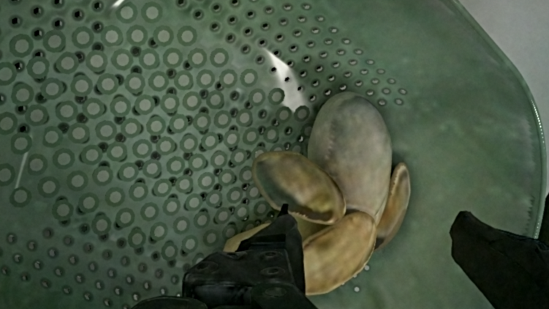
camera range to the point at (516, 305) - 0.135 meters.
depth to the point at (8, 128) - 0.205 meters.
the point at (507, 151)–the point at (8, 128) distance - 0.211 meters.
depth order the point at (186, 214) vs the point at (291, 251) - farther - The point at (186, 214).
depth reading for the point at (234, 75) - 0.250 meters.
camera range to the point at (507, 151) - 0.245 meters.
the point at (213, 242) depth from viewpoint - 0.271 meters.
